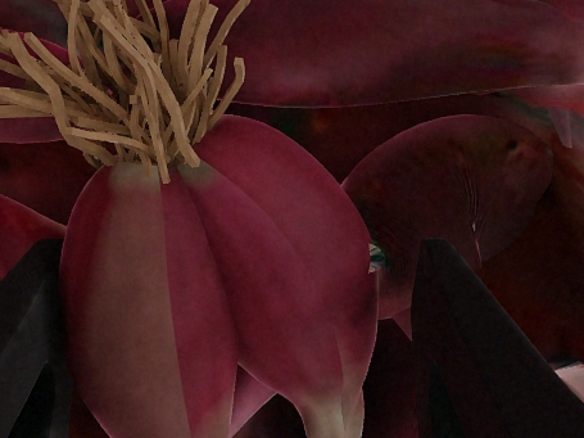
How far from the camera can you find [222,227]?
101mm

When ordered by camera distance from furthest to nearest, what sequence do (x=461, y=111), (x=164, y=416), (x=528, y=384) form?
(x=461, y=111) → (x=164, y=416) → (x=528, y=384)

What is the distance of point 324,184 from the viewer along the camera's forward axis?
106 millimetres

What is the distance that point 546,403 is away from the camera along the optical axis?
3.14 inches

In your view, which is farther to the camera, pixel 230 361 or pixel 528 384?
pixel 230 361

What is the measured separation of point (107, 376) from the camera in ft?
0.330

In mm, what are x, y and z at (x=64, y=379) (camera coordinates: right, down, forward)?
(-28, 20, 111)

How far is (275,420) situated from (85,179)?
0.161 feet

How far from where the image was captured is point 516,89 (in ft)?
0.404

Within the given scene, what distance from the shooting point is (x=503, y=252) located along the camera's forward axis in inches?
4.95

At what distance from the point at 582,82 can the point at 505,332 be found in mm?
40

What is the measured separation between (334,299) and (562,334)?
32 millimetres

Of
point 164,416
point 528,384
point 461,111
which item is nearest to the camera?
point 528,384

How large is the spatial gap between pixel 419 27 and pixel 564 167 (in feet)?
0.087

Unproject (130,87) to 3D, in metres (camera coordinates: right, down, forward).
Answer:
(-0.018, -0.014, 0.099)

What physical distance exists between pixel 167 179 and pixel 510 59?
0.046m

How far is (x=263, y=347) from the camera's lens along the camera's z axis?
0.107 metres

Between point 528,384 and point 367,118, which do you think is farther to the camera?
point 367,118

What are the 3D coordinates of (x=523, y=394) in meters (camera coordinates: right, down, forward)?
(0.020, 0.015, 0.081)

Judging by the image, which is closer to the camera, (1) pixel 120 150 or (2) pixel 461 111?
(1) pixel 120 150

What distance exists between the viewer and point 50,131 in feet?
0.412

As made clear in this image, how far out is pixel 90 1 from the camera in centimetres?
8.7
